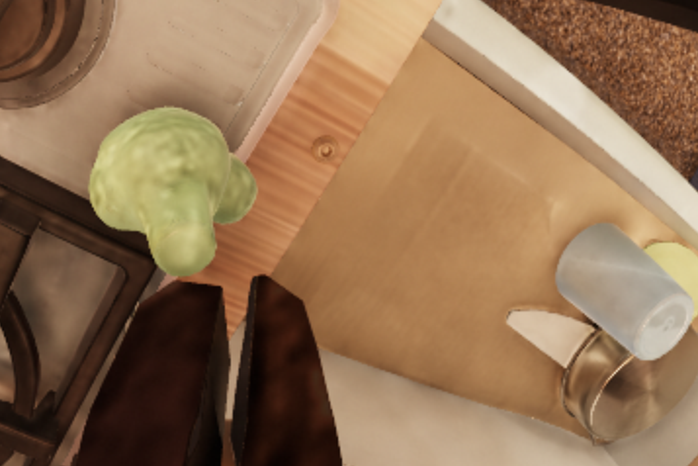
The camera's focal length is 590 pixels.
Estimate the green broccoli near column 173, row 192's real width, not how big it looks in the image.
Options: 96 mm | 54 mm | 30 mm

30 mm

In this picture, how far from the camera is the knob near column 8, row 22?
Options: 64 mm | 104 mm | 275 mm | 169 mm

104 mm

